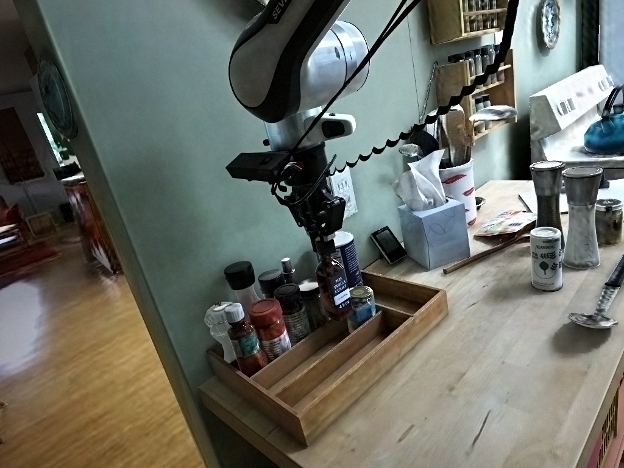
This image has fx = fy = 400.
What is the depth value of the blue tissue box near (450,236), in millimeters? 901 millimetres.
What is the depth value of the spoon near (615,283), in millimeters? 702 millimetres.
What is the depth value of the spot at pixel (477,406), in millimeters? 539 millimetres.
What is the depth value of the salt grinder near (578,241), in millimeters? 775 millimetres.
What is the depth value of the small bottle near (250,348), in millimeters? 634 millimetres.
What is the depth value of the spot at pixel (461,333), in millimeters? 685 millimetres.
